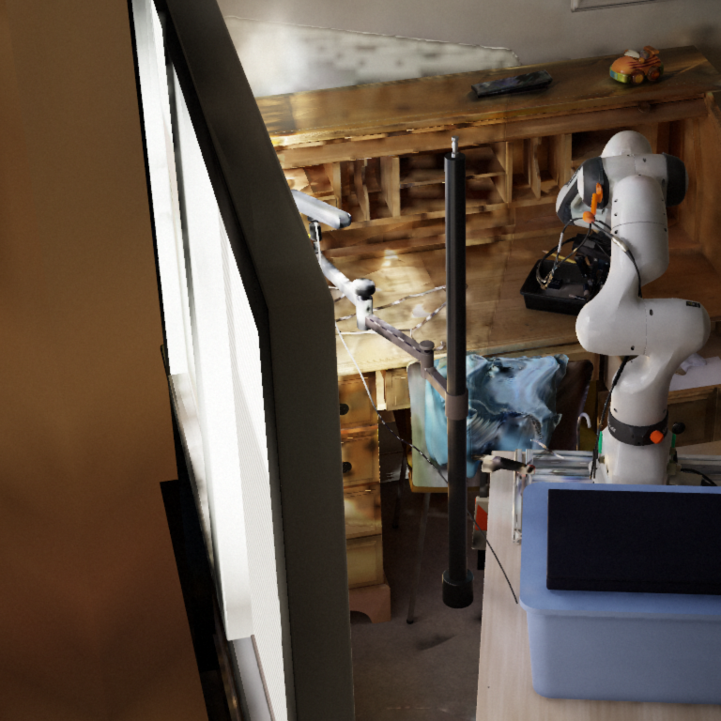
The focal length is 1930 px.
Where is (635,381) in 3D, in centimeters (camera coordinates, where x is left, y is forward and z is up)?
(-53.3, 374.7, -4.1)

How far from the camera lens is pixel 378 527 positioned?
4.602m

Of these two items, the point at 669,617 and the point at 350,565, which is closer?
the point at 669,617

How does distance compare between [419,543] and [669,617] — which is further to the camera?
[419,543]

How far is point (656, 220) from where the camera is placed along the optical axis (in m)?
3.723

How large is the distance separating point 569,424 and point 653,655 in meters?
1.126

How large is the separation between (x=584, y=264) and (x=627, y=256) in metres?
0.759

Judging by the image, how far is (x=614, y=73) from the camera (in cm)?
453.3

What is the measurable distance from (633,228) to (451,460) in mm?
593

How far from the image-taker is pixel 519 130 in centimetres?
447.4

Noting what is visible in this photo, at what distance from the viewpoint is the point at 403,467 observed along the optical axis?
16.190 feet

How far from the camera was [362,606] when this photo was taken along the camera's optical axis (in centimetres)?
472.4

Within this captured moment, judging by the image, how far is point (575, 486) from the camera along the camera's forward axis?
3568mm

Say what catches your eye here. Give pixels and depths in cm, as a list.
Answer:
- orange toy car (648, 65): 452.5 cm
- dark rectangular slab (526, 80): 452.2 cm
- black rectangular panel (586, 529): 339.5 cm

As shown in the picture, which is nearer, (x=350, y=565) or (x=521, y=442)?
(x=521, y=442)

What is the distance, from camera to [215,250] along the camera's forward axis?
299.1cm

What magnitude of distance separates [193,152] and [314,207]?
0.896m

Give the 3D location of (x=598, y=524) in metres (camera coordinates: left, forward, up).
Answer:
(-0.420, 3.406, -0.289)
